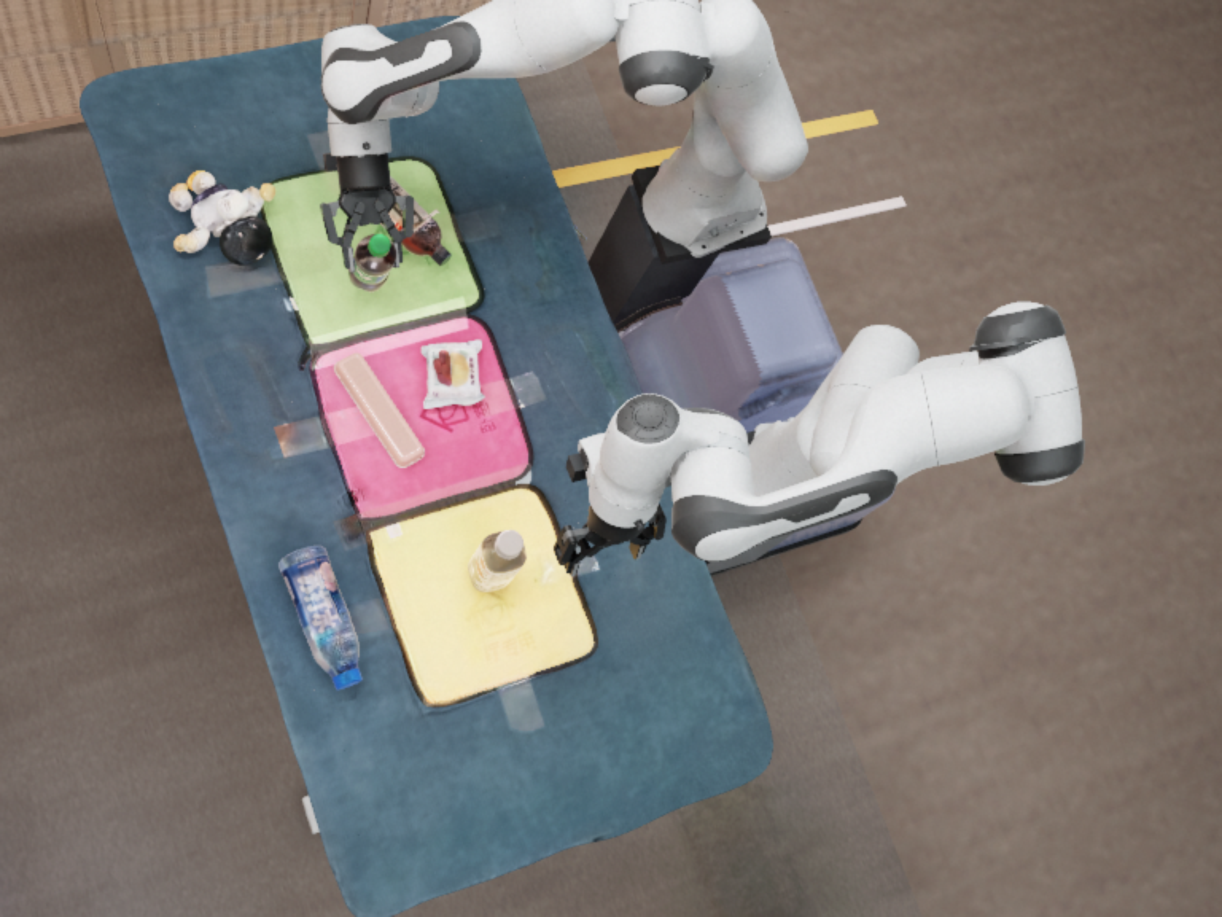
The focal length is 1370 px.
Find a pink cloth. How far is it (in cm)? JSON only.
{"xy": [486, 444], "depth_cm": 214.6}
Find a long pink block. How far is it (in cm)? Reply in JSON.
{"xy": [354, 366], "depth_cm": 210.3}
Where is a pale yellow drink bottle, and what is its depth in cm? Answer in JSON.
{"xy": [498, 569], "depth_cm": 194.0}
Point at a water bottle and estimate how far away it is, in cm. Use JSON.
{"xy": [330, 607], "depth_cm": 194.1}
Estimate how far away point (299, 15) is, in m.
2.710
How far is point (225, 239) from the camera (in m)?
2.089
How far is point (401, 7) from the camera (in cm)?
279.1
